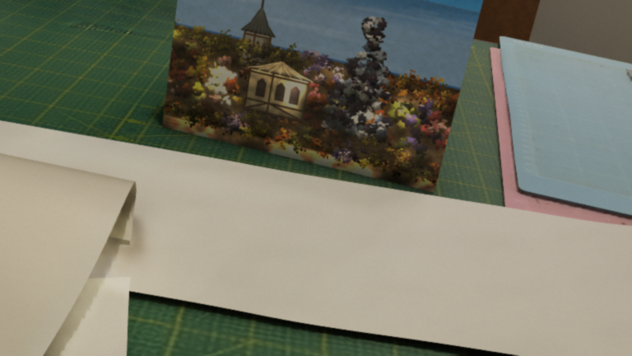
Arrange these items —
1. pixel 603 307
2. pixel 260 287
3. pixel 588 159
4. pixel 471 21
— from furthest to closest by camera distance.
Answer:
pixel 588 159 > pixel 471 21 > pixel 603 307 > pixel 260 287

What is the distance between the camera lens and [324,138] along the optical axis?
0.453 m

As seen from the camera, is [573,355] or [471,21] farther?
[471,21]

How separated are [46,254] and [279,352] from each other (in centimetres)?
8.3

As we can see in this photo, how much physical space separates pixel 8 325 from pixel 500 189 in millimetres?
283

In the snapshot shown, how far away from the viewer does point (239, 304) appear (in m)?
0.321

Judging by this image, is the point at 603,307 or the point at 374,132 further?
the point at 374,132

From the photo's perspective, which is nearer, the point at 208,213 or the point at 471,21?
the point at 208,213

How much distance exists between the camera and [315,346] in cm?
31.1

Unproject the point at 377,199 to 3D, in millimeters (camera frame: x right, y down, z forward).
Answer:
(29, 10, 425)

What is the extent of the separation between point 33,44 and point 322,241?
0.894ft

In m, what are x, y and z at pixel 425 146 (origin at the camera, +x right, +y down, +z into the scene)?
(0.054, -0.016, 0.445)

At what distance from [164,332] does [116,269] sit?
1.51 inches

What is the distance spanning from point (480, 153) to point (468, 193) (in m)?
0.064

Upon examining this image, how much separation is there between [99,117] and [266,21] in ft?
0.334

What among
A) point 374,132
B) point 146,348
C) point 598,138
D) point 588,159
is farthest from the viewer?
point 598,138

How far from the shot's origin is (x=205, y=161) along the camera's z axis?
430 millimetres

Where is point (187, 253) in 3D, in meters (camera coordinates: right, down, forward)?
(-0.049, 0.029, 0.347)

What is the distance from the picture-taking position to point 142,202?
0.380m

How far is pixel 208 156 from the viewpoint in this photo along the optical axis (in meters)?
0.445

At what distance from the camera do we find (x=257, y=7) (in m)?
0.435

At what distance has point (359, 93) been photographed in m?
0.442

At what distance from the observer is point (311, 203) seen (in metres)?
0.409
